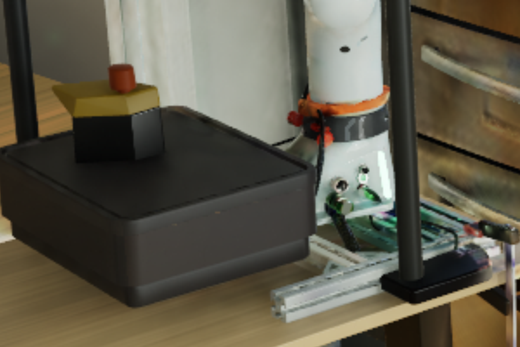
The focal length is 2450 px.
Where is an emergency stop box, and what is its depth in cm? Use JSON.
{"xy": [108, 124], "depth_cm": 345.8}
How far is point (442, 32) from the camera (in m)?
4.236
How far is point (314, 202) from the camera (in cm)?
341.5
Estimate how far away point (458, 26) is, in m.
4.198
